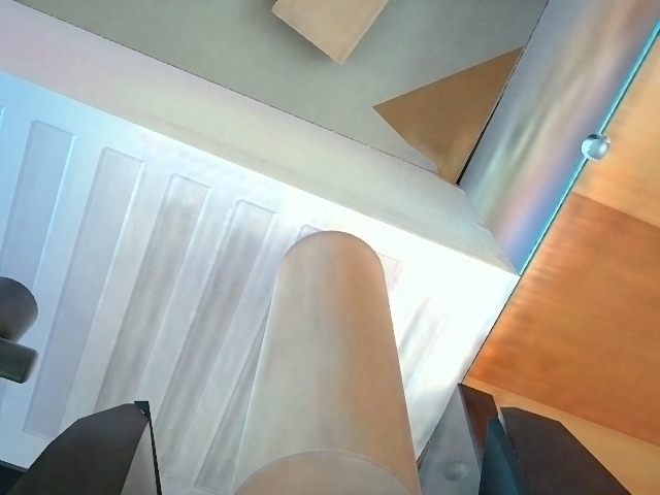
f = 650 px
Q: Tell me the distance from the viewpoint to the tall wooden cylinder seen at (x=337, y=300). Tell me briefly.
A: About 131 millimetres from the camera.
Q: I want to know how far pixel (x=568, y=292) is from the camera. Tell me briefly.
A: Estimated at 176 millimetres.
Q: How much distance separates the camera from pixel (x=501, y=392)? Tell me briefly.
A: 188 millimetres or so.
Q: From where this photo was taken, how far away is pixel (x=549, y=378)? Tell me briefly.
A: That's 186 millimetres.
Q: Which is farther from the spot the photo was taken from, pixel (x=331, y=494) or pixel (x=2, y=341)? Tell me briefly.
A: I'd go with pixel (x=2, y=341).
Q: What's the range from the camera to pixel (x=394, y=432)? Tell me briefly.
A: I'd estimate 98 millimetres.
